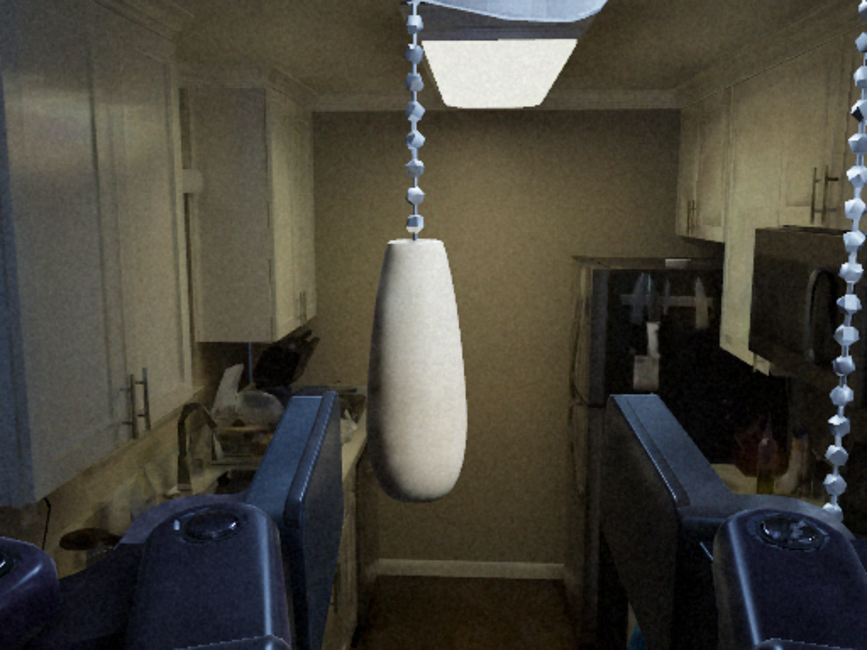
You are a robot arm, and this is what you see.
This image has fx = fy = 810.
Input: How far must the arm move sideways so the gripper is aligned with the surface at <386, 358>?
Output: Left by 0.5 inches
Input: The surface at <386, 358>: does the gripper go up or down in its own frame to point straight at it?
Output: Up
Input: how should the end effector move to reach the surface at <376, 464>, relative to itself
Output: Left by 0.6 inches, down by 0.2 inches, forward by 0.2 inches
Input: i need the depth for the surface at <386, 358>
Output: Approx. 4.9 inches
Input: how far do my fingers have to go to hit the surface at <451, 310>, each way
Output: Left by 0.1 inches, up by 0.8 inches, forward by 0.4 inches
